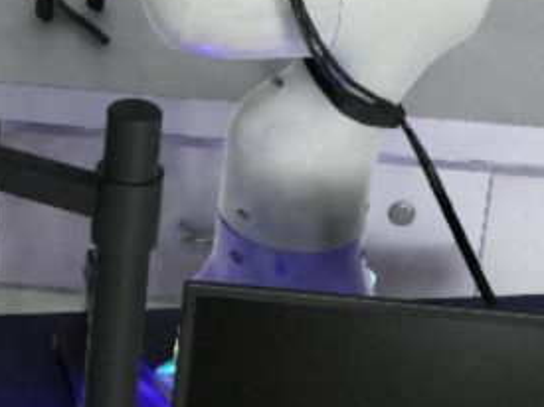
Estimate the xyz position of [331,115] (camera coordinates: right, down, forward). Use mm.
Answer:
(42, -63, 2366)

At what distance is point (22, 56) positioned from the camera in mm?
2986

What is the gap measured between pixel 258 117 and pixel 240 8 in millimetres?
121

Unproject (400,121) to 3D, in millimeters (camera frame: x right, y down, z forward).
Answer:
(93, -59, 2385)

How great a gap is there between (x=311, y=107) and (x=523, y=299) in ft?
1.511

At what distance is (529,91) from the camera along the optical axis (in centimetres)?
301.6

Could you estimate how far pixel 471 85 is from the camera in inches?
118.74

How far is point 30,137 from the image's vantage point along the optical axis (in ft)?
9.720

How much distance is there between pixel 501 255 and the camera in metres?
3.016

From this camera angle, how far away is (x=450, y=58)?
3063 mm

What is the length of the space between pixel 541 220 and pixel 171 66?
1.191 feet

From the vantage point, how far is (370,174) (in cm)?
241.4

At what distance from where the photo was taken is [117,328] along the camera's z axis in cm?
188.1

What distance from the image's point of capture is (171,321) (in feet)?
8.806

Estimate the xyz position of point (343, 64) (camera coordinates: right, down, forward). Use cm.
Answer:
(5.1, -9.9, 235.8)
